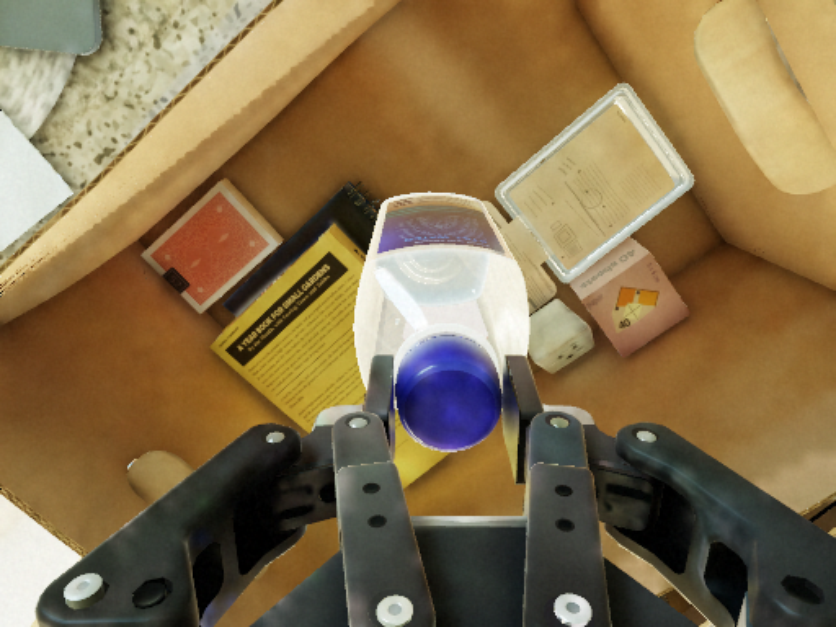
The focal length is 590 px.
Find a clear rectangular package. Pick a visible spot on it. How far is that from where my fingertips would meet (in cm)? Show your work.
Where the fingertips would meet: pixel (446, 382), depth ≈ 18.4 cm
Clear rectangular package: pixel (572, 231), depth ≈ 46.6 cm
Forward = object depth - fingertip depth = 46.6 - 18.4 = 28.2 cm
Right of the fingertips ≈ 11.3 cm
Down from the fingertips ≈ -8.6 cm
Total distance = sqrt(forward^2 + right^2 + down^2) = sqrt(28.2^2 + 11.3^2 + (-8.6)^2) = 31.6 cm
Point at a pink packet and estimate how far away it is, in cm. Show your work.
Pixel: (608, 293)
Edge pixels: (600, 256), (657, 334)
Apparent span = sqrt((657 - 600)^2 + (334 - 256)^2) = 97 px
Real span ≈ 7.5 cm
Distance = focal length * real span / apparent span = 590 * 7.5 / 97 = 45.6 cm
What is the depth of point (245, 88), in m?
0.279
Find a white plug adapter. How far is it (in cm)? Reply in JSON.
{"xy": [559, 324], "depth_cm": 46.6}
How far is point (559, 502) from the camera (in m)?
0.105
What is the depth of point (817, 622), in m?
0.086
